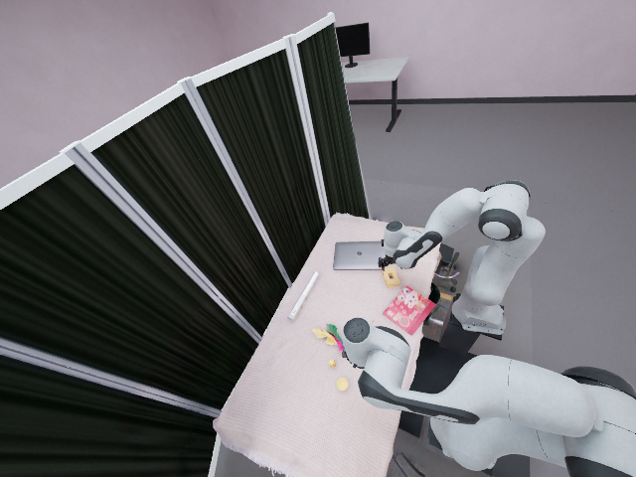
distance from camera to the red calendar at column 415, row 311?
51.2 in.
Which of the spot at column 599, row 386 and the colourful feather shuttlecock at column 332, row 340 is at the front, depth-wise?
The spot at column 599, row 386 is closer to the camera.
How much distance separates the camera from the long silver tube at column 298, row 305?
Approximately 56.1 in.
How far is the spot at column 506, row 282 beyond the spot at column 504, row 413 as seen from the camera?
Depth difference is 16.9 in.
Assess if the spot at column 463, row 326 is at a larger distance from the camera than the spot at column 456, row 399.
Yes
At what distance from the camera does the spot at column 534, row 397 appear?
About 17.6 in.
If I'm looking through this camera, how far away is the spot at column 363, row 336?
Depth: 25.4 in.
